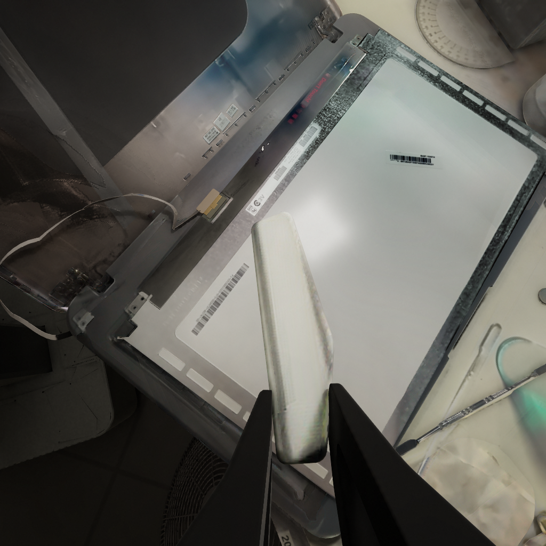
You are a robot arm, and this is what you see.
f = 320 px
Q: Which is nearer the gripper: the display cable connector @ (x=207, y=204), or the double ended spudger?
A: I'd say the display cable connector.
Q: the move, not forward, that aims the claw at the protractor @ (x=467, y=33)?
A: 19.9 centimeters to the right and 14.5 centimeters up, roughly.
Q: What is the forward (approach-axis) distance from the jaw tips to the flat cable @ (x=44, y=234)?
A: The flat cable @ (x=44, y=234): 14.5 centimeters.
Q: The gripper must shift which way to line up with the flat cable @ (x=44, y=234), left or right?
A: Left.
